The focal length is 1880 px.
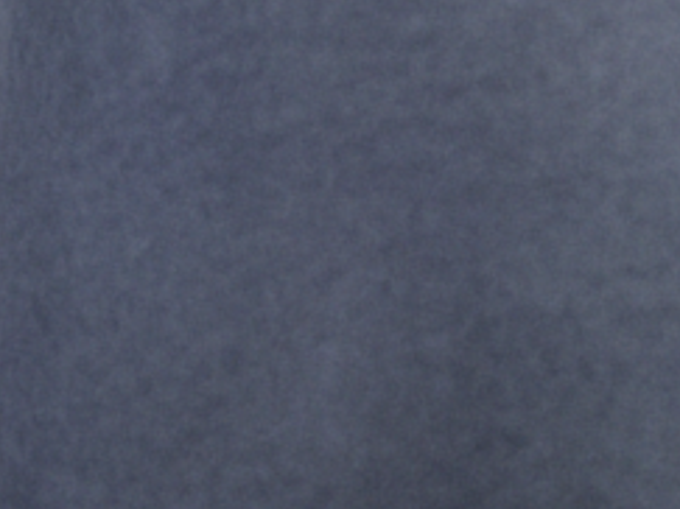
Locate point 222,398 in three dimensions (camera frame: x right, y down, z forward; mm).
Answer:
(-7, 9, 120)

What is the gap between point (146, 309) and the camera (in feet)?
0.400

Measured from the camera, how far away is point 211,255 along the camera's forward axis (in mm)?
119

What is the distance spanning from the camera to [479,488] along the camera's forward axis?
11.6 centimetres

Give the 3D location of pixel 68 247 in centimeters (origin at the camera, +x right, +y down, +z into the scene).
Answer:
(-1.8, -0.1, 12.6)

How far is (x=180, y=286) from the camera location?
12.1 centimetres

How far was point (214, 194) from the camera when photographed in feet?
0.392

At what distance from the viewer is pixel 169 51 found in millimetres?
121

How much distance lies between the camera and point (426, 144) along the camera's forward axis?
0.115 m

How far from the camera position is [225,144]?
11.9 centimetres

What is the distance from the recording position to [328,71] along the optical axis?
11.6 cm
